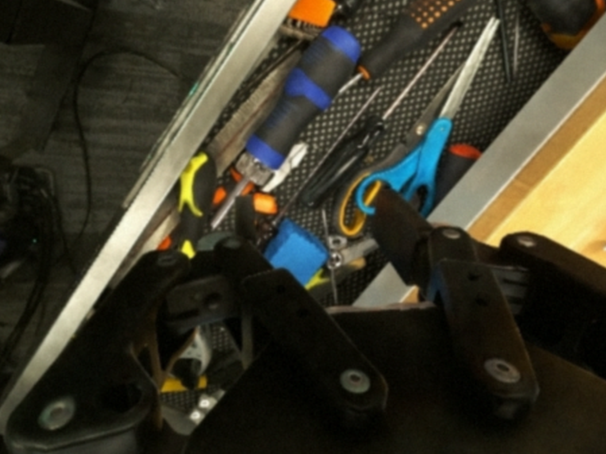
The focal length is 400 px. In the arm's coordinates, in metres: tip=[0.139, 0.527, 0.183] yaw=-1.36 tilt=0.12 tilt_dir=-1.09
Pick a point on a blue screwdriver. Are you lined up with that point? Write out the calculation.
Blue screwdriver: pixel (307, 104)
Going straight down, the gripper lands at: (249, 130)
Gap right in the picture ≈ 0.040 m
Gap up in the picture ≈ 0.023 m
Picture right, in the arm's axes = (cos(yaw), sin(yaw)) = (cos(-1.36), sin(-1.36)) = (0.209, -0.978)
Picture up, in the arm's axes = (-sin(yaw), cos(yaw)) = (0.978, 0.209)
Move = gap right · picture right + gap up · picture up = 0.040 · (0.209, -0.978) + 0.023 · (0.978, 0.209) = (0.031, -0.034) m
Goal = tip + move = (0.139, 0.527) + (0.031, -0.034) = (0.170, 0.493) m
Length of the move = √(0.031² + (-0.034)²) = 0.046 m
Lined up (within 0.02 m)? 0.046 ≥ 0.02, so no
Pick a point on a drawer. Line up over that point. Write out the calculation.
Drawer: pixel (166, 156)
Going straight down, the gripper lands at: (249, 130)
Gap right in the picture ≈ -0.063 m
Gap up in the picture ≈ -0.005 m
Picture right, in the arm's axes = (cos(yaw), sin(yaw)) = (cos(-1.36), sin(-1.36)) = (0.209, -0.978)
Picture up, in the arm's axes = (-sin(yaw), cos(yaw)) = (0.978, 0.209)
Move = gap right · picture right + gap up · picture up = -0.063 · (0.209, -0.978) + (-0.005) · (0.978, 0.209) = (-0.018, 0.061) m
Goal = tip + move = (0.139, 0.527) + (-0.018, 0.061) = (0.121, 0.588) m
Length of the move = √((-0.018)² + 0.061²) = 0.064 m
Lined up already (within 0.02 m)? 0.064 ≥ 0.02, so no
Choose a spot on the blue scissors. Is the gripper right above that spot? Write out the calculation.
Blue scissors: pixel (427, 153)
Going straight down, the gripper lands at: (249, 130)
Gap right in the picture ≈ 0.155 m
Gap up in the picture ≈ -0.025 m
Picture right, in the arm's axes = (cos(yaw), sin(yaw)) = (cos(-1.36), sin(-1.36)) = (0.209, -0.978)
Picture up, in the arm's axes = (-sin(yaw), cos(yaw)) = (0.978, 0.209)
Move = gap right · picture right + gap up · picture up = 0.155 · (0.209, -0.978) + (-0.025) · (0.978, 0.209) = (0.008, -0.157) m
Goal = tip + move = (0.139, 0.527) + (0.008, -0.157) = (0.147, 0.370) m
Length of the move = √(0.008² + (-0.157)²) = 0.157 m
Lined up (within 0.02 m)? 0.157 ≥ 0.02, so no
